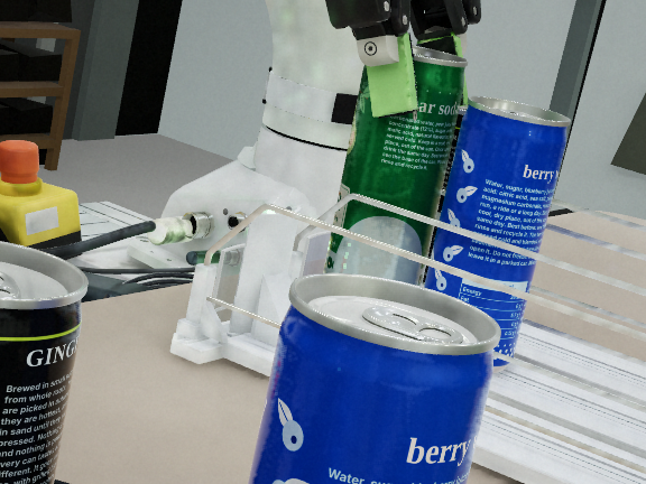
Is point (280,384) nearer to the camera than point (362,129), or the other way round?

point (280,384)

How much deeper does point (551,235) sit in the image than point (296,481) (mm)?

~833 millimeters

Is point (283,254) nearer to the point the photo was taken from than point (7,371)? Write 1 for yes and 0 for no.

0

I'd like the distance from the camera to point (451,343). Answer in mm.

~352 millimeters

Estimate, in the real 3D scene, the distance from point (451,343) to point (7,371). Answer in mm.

~108 millimeters

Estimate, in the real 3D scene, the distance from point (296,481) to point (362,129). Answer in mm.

~428 millimeters

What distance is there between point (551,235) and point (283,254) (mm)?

~484 millimeters

